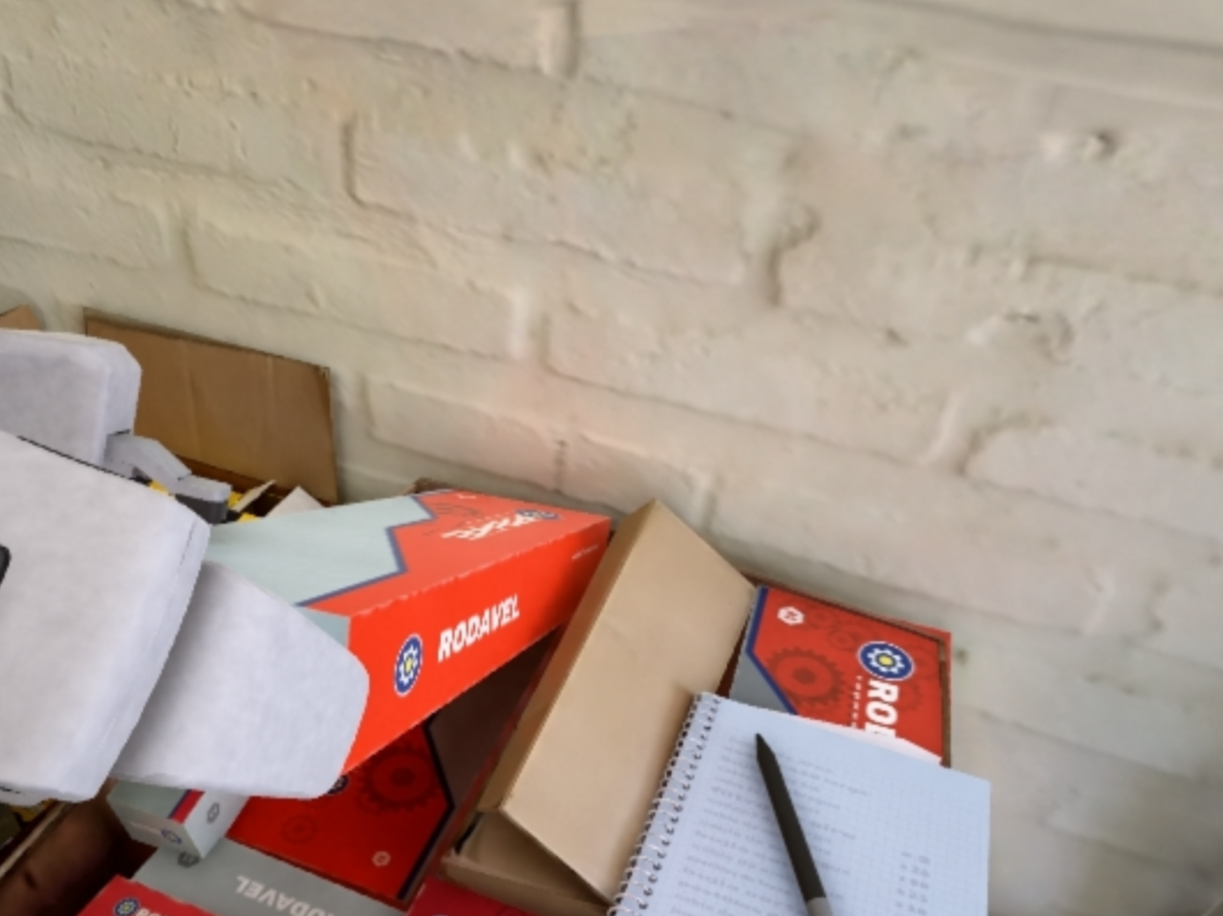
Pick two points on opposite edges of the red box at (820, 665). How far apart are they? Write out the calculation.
True span ≈ 12.2 cm
Edge pixels: (743, 641), (941, 703)
Span in pixels = sqrt((941 - 743)^2 + (703 - 641)^2) = 207 px
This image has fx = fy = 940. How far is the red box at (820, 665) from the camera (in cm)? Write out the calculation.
Distance = focal length * true span / span in pixels = 940 * 12.2 / 207 = 55.4 cm
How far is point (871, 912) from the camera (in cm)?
44.1
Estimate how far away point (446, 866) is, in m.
0.46
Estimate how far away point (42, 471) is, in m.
0.19
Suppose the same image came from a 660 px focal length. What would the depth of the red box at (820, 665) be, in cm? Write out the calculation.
Distance = focal length * true span / span in pixels = 660 * 12.2 / 207 = 38.9 cm
